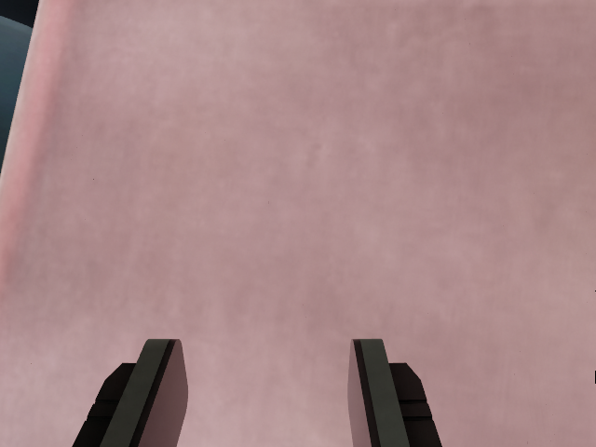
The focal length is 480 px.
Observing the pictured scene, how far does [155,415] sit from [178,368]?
1.7 cm

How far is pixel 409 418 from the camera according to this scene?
0.303 ft

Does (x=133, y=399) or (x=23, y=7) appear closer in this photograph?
(x=133, y=399)

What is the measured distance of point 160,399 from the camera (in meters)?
0.095

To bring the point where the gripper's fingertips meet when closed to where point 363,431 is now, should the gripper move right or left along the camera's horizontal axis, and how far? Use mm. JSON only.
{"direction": "right", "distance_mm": 20}

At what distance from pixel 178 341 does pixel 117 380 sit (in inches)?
0.58

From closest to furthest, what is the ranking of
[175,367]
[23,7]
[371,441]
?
[371,441] < [175,367] < [23,7]

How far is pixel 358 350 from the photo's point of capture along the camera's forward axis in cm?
10.3

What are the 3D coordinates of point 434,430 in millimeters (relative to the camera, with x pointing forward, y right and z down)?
(90, 26, 39)

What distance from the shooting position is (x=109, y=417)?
0.092 metres

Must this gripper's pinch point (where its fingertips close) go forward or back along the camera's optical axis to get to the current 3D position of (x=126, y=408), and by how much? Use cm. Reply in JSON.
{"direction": "back", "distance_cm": 2.0}

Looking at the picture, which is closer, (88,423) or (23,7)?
(88,423)

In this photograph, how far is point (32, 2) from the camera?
1.629 ft

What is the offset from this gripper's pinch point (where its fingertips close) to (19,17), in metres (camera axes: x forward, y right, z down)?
(0.434, -0.311, -0.272)

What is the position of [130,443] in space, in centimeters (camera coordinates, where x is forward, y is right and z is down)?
(8.3, -2.9, 3.8)

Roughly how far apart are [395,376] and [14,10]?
23.80 inches

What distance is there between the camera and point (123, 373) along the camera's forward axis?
0.102m

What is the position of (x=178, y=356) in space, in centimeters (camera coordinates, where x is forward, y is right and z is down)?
(10.8, -2.7, 3.0)

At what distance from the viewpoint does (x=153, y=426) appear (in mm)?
90

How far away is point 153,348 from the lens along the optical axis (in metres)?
0.103

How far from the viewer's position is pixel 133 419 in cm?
8.7

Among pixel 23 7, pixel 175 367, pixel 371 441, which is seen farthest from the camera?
pixel 23 7

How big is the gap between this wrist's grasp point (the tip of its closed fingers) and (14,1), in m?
0.561

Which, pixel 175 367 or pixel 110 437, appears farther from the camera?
pixel 175 367

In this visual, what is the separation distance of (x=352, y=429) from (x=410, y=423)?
0.021 meters

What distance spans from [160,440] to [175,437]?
1.2 centimetres
